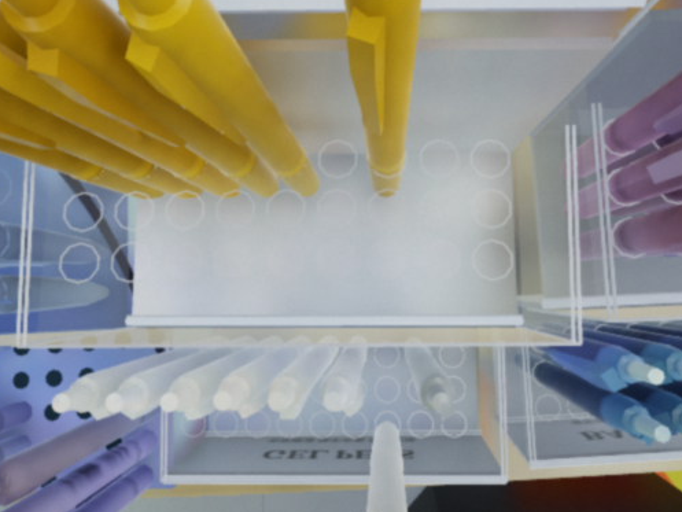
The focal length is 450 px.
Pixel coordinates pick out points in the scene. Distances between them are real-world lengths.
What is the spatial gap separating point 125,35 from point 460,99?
0.308 feet

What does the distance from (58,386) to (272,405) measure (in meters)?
0.17

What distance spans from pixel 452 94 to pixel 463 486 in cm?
98.9

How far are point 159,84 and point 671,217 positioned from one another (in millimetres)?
119

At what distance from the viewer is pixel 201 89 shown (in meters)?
0.08

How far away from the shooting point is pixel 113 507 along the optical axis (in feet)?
0.69

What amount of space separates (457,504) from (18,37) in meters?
0.98

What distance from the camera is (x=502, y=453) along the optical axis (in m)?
0.21

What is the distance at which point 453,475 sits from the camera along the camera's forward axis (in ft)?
0.71

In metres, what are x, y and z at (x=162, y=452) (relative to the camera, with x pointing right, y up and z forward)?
(-0.083, -0.094, 0.229)

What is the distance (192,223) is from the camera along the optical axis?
0.656 ft

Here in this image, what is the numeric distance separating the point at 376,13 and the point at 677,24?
0.297 ft

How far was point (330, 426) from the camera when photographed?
0.27 metres

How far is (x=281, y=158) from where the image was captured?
127mm

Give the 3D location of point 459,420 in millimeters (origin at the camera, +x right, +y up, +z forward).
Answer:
(74, -98, 265)

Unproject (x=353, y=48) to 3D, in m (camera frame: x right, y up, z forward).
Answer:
(0.003, 0.032, 0.068)

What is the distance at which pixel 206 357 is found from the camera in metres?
0.20

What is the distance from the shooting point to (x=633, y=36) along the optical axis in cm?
10.8
